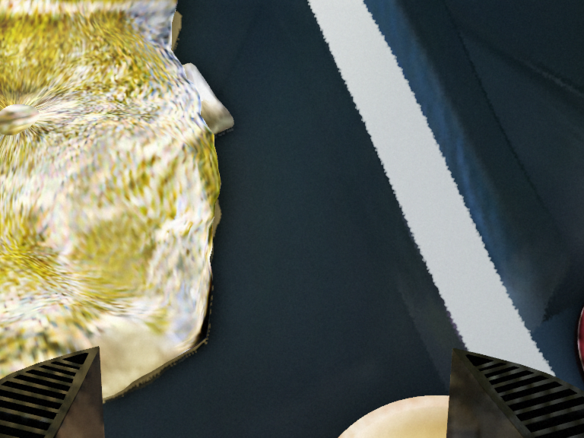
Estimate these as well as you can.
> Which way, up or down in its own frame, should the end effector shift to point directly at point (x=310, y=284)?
Down.
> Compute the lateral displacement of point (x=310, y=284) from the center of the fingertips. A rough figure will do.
Right by 3 cm.
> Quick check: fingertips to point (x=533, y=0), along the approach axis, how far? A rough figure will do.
30 cm.
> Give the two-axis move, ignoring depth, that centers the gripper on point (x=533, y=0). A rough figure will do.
Right by 16 cm and up by 8 cm.
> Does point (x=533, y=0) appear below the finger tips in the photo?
No.
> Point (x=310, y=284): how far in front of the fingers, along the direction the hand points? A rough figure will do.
19 cm.
